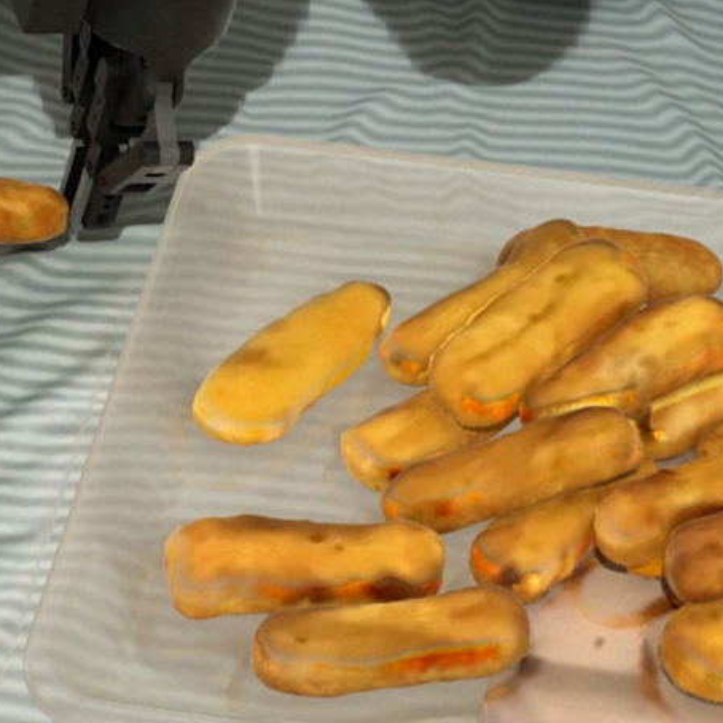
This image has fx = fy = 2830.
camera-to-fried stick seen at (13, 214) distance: 1.34 m.
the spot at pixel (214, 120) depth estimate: 1.47 m.
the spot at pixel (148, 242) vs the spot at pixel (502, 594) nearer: The spot at pixel (502, 594).
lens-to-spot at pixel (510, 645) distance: 1.18 m.
